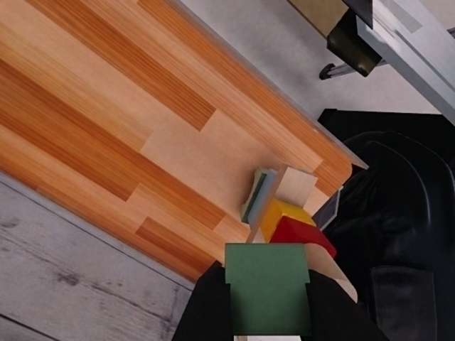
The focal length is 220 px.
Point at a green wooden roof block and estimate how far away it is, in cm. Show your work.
Location: (259, 290)
Edge pixels: (230, 289), (305, 289)
Apparent span = 305 - 230 = 75 px
Actual span ≈ 2.5 cm
Depth = focal length × actual span / apparent span = 220 × 2.5 / 75 = 7.3 cm
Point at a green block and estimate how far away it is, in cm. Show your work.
Location: (259, 180)
Edge pixels: (241, 222), (262, 167)
Apparent span = √((262 - 241)² + (222 - 167)²) = 59 px
Actual span ≈ 6.4 cm
Depth = focal length × actual span / apparent span = 220 × 6.4 / 59 = 23.9 cm
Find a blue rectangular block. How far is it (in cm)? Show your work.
Location: (264, 187)
Edge pixels: (249, 224), (274, 169)
Apparent span = √((274 - 249)² + (224 - 169)²) = 60 px
Actual span ≈ 6.1 cm
Depth = focal length × actual span / apparent span = 220 × 6.1 / 60 = 22.4 cm
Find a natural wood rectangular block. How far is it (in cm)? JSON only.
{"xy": [295, 187], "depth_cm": 19.0}
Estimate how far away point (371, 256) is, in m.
0.337
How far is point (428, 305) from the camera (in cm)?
33.6
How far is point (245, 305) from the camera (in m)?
0.073
